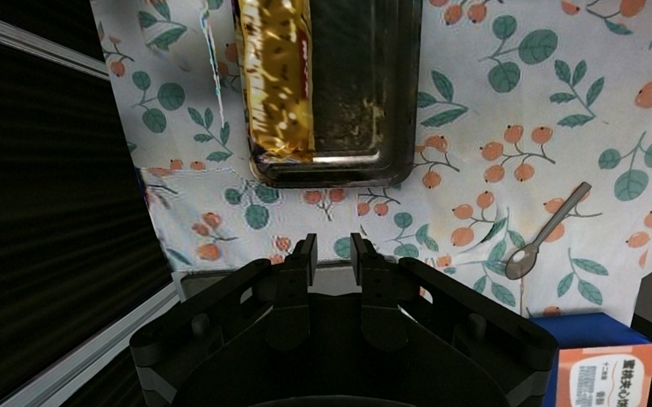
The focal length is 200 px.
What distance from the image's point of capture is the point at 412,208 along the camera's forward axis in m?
0.25

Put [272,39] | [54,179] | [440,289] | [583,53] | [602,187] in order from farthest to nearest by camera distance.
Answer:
[54,179] → [602,187] → [583,53] → [272,39] → [440,289]

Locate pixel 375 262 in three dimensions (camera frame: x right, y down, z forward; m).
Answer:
(0.026, 0.031, 0.106)

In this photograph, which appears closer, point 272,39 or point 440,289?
point 440,289

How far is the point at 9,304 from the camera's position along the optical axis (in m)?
0.24

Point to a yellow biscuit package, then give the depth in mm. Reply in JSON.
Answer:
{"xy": [280, 106], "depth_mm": 183}

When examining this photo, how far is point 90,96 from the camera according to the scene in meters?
0.43

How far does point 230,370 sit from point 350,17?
0.964ft

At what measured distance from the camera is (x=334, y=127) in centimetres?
23.8

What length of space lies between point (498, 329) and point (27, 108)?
634 mm

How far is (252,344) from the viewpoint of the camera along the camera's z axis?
6.2cm

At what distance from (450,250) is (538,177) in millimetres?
126

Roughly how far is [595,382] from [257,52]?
50.1cm

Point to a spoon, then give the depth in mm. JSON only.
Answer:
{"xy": [517, 268], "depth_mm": 254}

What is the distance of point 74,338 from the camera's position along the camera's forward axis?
27.5 cm

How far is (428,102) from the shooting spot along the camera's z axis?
225 millimetres

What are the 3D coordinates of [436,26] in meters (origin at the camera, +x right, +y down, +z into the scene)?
(0.115, -0.184, 0.209)

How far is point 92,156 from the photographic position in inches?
15.21

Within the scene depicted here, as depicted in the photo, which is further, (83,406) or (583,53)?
(83,406)
